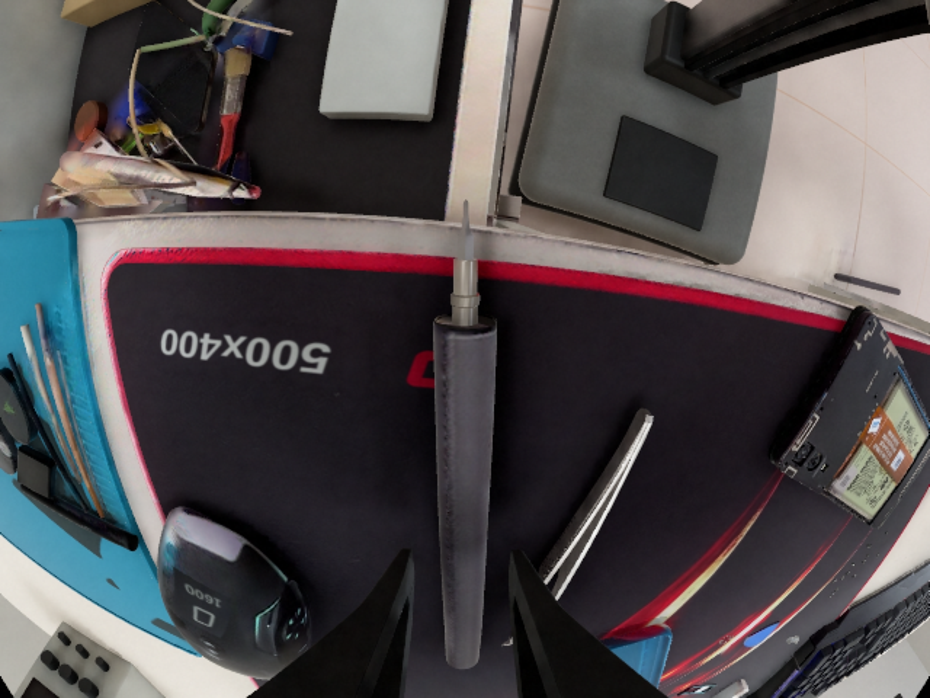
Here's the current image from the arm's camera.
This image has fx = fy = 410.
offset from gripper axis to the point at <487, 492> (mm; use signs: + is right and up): (8, 23)
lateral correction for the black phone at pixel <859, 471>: right
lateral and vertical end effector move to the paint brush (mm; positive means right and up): (-146, 218)
